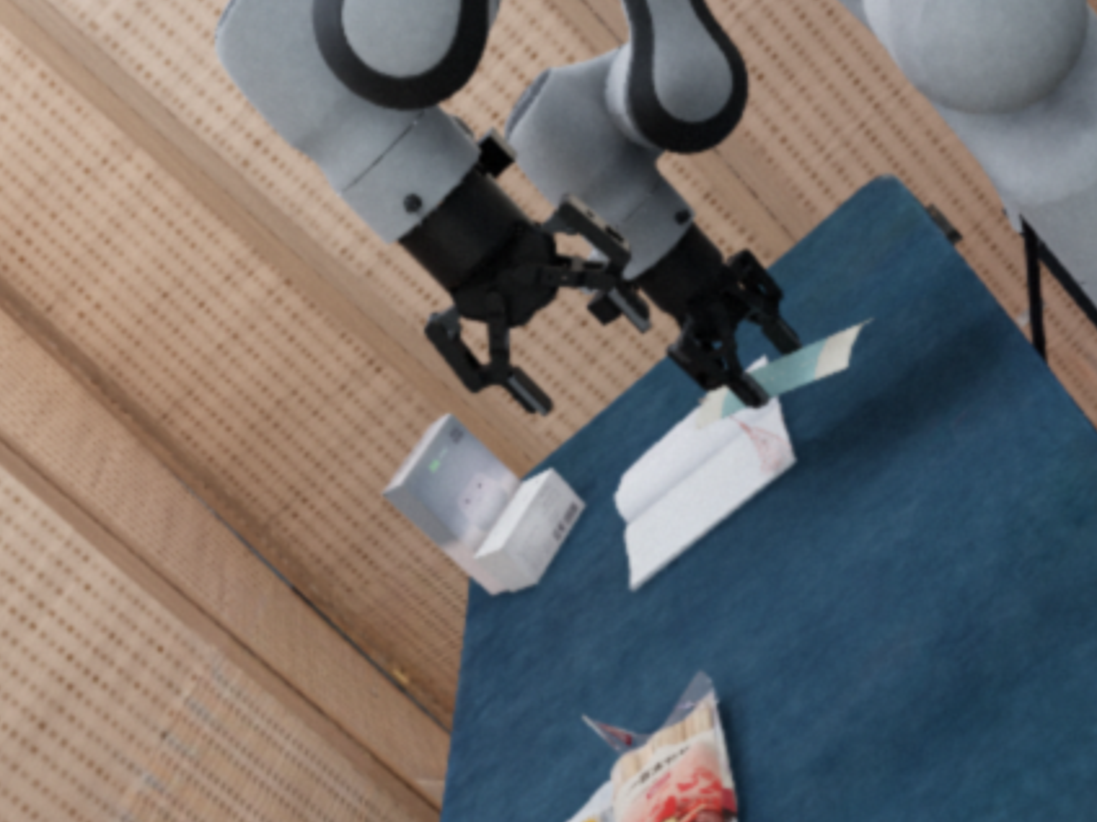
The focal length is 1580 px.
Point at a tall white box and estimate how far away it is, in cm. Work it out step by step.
Pixel: (448, 513)
Edge pixels: (436, 542), (504, 468)
Apparent size = √((504 - 436)² + (542 - 468)²) = 100 px
Physical size ≈ 12.4 cm
Depth = focal length · physical size / apparent size = 1580 · 12.4 / 100 = 195.9 cm
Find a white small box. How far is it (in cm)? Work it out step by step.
Pixel: (526, 528)
Edge pixels: (498, 581), (563, 482)
Apparent size = √((563 - 498)² + (581 - 482)²) = 118 px
Physical size ≈ 14.1 cm
Depth = focal length · physical size / apparent size = 1580 · 14.1 / 118 = 188.8 cm
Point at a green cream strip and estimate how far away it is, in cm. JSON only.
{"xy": [836, 358], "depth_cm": 136.8}
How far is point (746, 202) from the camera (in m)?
2.34
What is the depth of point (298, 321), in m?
2.41
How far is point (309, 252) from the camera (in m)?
2.33
